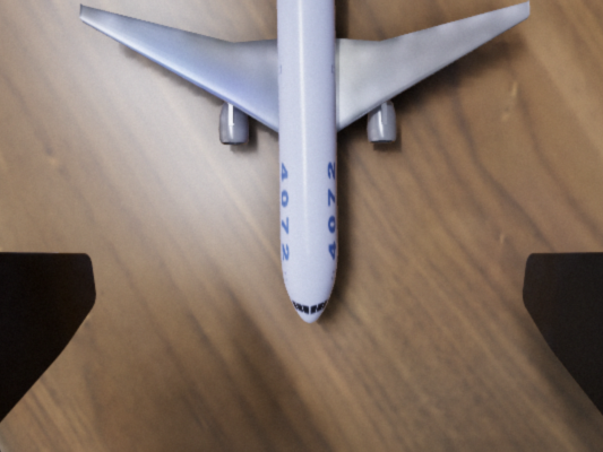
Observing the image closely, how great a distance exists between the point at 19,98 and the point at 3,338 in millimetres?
113

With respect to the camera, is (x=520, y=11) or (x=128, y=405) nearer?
(x=520, y=11)

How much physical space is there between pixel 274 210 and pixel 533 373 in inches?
3.90

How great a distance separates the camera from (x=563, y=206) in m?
0.160

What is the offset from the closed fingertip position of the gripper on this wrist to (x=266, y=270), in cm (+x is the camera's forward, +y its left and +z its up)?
(6.2, 1.3, -0.5)

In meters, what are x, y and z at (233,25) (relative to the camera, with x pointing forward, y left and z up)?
(0.162, 0.021, 0.063)

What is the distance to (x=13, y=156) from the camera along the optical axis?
16.5 centimetres

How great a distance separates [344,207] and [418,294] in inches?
1.45

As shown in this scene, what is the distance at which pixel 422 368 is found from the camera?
0.535ft

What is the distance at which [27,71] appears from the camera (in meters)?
0.164

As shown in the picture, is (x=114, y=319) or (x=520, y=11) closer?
(x=520, y=11)

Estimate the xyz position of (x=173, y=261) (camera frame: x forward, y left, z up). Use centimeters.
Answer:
(16.5, 4.1, -1.1)

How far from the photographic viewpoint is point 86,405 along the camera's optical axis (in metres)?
0.167

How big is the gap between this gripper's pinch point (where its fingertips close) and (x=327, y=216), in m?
0.041

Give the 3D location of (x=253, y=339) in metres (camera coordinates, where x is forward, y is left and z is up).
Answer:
(0.165, 0.015, -0.037)

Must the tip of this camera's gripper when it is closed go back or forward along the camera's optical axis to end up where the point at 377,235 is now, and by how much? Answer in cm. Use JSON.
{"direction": "forward", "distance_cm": 6.0}

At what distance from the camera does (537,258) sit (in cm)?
9.3

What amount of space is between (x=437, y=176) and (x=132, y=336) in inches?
4.34

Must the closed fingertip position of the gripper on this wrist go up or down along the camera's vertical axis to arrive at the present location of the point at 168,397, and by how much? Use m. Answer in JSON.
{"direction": "down", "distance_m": 0.046}

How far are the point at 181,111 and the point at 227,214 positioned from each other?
36 mm

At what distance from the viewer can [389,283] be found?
0.534 ft

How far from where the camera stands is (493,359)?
6.39 inches

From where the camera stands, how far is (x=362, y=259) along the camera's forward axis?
16.3cm
